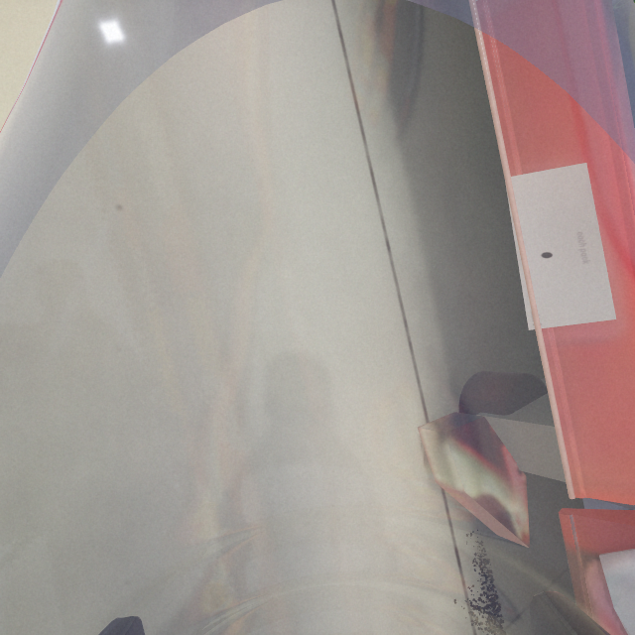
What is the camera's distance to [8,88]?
16.2cm

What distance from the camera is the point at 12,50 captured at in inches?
6.44

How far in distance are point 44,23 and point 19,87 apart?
0.028 meters

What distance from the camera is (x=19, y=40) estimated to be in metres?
0.165

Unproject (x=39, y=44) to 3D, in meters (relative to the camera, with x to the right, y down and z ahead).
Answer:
(-0.103, -0.101, 0.168)

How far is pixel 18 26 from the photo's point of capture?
165mm

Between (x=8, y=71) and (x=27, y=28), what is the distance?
0.019 metres

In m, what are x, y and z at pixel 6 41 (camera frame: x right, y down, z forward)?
(-0.111, -0.099, 0.163)

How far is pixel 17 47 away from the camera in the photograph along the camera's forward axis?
0.540 feet

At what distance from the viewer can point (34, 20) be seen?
168 millimetres

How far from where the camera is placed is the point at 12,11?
0.539 feet

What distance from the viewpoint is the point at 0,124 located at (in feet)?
0.527

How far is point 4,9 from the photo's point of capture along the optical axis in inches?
6.42

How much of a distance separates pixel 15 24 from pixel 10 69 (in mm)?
17

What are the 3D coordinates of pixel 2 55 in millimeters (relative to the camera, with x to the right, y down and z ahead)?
(-112, -93, 162)
